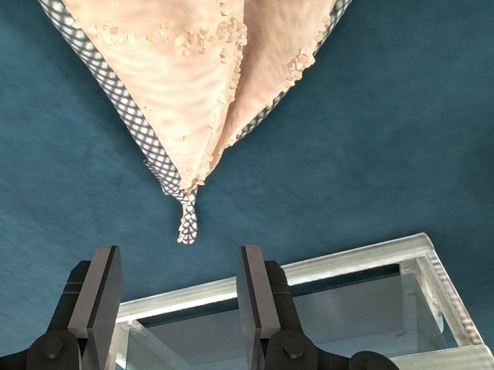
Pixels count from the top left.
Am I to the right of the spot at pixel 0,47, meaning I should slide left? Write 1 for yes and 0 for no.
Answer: 1
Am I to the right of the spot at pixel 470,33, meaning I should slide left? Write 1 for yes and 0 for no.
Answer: 0
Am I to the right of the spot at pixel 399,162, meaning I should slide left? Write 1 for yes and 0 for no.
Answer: 0
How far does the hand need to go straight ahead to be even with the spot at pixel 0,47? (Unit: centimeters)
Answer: 4.0 centimeters
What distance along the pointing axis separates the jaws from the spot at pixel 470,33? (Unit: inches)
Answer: 1.5 inches
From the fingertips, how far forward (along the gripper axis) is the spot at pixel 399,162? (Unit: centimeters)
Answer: 5.4 centimeters
